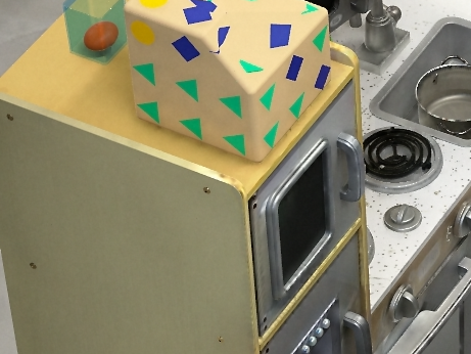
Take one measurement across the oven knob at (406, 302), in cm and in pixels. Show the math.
True size ≈ 4.7 cm
Opposite edges: (406, 286), (406, 318)
Size in the image = 318 − 286 = 32 px
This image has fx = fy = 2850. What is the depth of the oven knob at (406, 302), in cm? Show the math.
Distance = focal length × true size / size in the image = 2850 × 4.7 / 32 = 418.6 cm
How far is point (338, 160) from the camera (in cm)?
360.4
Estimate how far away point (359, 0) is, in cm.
388.1
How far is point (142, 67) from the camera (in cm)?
341.5
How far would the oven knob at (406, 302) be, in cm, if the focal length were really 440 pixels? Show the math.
Distance = focal length × true size / size in the image = 440 × 4.7 / 32 = 64.6 cm
